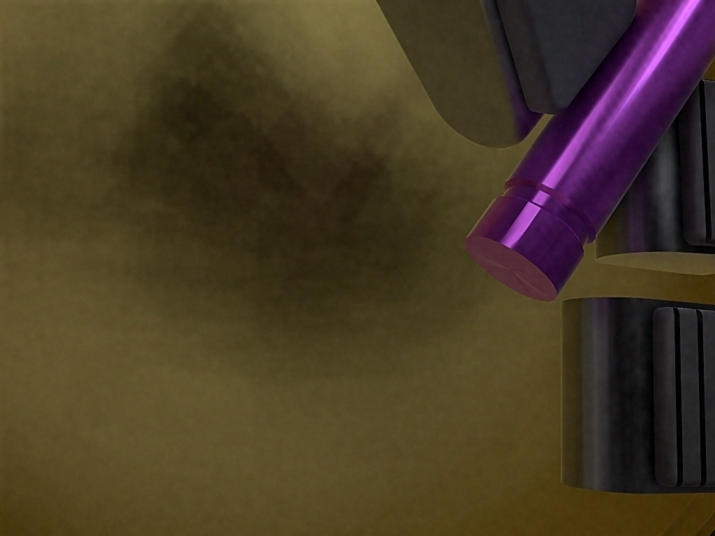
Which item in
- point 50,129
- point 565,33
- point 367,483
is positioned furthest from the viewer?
point 367,483

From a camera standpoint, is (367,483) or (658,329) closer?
(658,329)

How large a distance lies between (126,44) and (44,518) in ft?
0.317

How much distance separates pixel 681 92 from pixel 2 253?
4.84 inches

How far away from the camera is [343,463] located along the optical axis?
0.171 metres

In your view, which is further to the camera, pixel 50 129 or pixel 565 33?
pixel 50 129

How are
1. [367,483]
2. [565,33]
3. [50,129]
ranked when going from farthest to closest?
[367,483], [50,129], [565,33]

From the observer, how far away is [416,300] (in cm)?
17.1

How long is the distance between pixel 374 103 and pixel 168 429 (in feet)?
0.267

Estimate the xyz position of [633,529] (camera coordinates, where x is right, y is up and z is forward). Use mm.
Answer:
(70, -67, 195)

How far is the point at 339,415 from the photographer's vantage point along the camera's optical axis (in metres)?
0.169

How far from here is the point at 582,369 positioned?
0.302 feet

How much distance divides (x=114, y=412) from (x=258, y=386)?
3.0 centimetres

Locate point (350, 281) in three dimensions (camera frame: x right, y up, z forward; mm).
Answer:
(-1, -3, 167)

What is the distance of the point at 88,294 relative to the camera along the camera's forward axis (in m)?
0.153

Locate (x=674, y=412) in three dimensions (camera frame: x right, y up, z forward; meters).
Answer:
(0.036, -0.017, 0.088)

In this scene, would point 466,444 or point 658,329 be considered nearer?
point 658,329

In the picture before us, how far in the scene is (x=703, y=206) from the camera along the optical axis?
0.302 ft

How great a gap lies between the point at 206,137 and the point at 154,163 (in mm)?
12

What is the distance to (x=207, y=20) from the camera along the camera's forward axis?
153 millimetres

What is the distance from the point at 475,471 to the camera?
0.592ft

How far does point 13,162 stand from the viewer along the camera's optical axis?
146 mm
